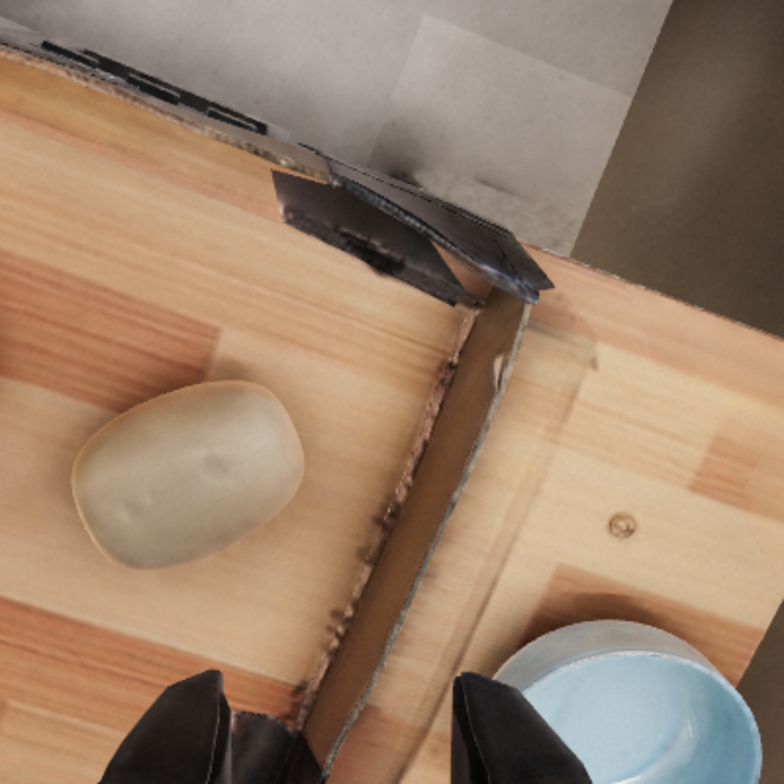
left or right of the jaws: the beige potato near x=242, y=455 left
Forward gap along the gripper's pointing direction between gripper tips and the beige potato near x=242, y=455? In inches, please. 2.2 inches
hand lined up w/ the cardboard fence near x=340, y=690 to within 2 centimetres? no
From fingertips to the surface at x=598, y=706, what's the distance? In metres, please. 0.135 metres
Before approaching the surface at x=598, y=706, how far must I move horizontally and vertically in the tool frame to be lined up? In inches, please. right 2.9 inches, then down 2.0 inches
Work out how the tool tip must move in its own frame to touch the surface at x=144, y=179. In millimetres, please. left 46 millimetres, then up 93 millimetres, then forward 89 millimetres
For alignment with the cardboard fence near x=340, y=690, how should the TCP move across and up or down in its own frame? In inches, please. right 0.1 inches, then down 1.6 inches
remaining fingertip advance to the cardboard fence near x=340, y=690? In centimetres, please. 8.8 centimetres
